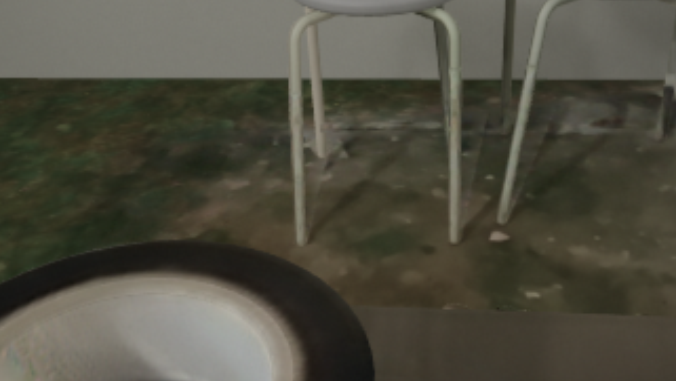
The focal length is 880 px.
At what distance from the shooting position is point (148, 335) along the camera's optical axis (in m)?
0.12

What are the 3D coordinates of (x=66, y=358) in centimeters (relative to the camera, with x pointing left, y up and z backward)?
(3.7, -2.3, -11.9)

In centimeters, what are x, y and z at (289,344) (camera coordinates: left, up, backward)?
(0.6, -1.9, -10.7)

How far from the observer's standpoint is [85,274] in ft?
0.40

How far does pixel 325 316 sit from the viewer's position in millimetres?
111

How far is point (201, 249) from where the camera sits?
0.13 meters

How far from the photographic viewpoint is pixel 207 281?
11.9cm

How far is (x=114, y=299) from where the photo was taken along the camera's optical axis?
0.388ft

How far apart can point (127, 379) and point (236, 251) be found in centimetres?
2.4

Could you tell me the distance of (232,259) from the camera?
12.3 cm

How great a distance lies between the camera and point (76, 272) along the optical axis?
0.12 m

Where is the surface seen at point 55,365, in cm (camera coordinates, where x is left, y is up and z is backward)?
(3.8, -2.4, -11.8)

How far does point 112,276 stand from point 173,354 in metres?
0.01

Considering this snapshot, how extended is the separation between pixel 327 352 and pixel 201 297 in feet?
0.07

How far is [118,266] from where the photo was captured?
0.12 m
